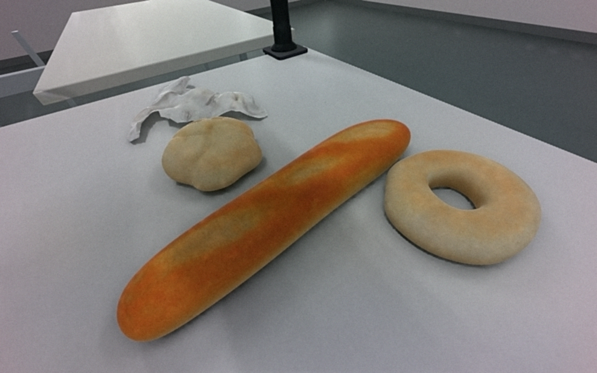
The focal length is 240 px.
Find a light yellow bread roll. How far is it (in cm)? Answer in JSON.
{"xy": [217, 140], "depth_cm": 22.5}
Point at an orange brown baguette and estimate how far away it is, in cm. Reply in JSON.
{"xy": [162, 301], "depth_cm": 13.3}
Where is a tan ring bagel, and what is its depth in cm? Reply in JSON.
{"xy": [494, 242], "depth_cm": 14.9}
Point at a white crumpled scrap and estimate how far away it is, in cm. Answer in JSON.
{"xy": [181, 105], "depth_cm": 33.3}
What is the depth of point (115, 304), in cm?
16.4
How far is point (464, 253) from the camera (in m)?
0.153
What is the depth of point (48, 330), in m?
0.156
